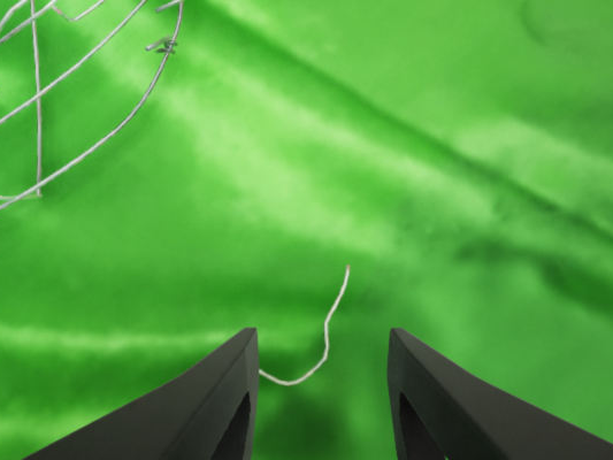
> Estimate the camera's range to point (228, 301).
13.6 centimeters
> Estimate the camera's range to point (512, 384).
12.8 centimeters
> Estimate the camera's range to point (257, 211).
14.2 centimeters
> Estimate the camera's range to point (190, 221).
14.3 centimeters
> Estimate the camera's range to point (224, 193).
14.4 centimeters
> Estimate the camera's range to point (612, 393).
12.6 centimeters
